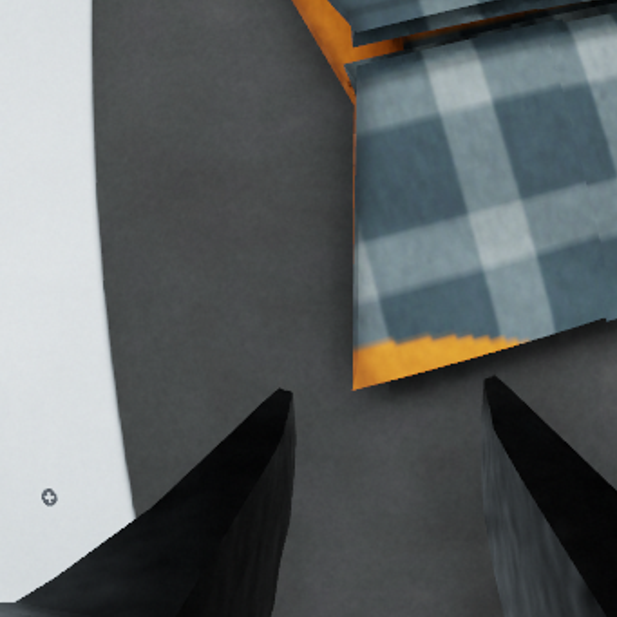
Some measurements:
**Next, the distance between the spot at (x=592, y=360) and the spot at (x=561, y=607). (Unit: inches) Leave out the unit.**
4.7

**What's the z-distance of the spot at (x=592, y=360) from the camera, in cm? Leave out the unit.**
18.1

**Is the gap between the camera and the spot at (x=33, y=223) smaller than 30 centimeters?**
Yes

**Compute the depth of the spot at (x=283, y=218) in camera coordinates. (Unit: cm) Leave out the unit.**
19.6

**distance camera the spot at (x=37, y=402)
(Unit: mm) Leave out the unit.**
196

